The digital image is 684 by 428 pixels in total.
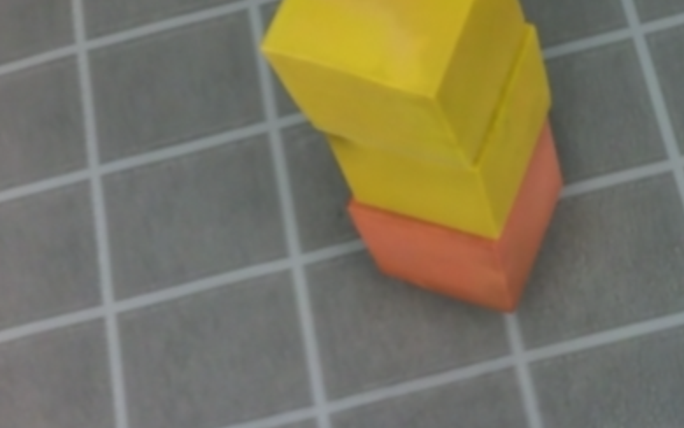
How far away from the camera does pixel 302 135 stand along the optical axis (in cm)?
40.1

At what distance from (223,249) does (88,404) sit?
49mm

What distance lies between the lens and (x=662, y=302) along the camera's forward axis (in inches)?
14.16

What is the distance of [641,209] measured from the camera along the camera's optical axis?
1.217ft

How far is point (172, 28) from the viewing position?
424 millimetres

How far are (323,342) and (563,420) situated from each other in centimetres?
6.1

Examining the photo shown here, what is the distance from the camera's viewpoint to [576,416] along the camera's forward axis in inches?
13.87

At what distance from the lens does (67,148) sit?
1.362 ft

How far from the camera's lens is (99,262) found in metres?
0.40

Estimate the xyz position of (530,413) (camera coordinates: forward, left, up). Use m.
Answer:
(0.355, -0.043, -0.045)

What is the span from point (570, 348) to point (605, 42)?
8.2 centimetres

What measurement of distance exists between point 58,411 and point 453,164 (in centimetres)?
13.1

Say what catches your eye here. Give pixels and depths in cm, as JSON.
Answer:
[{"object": "orange cube", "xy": [497, 269], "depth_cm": 34.7}]

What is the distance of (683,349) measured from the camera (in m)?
0.35

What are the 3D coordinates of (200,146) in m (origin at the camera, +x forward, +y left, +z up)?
(0.407, 0.036, 0.017)
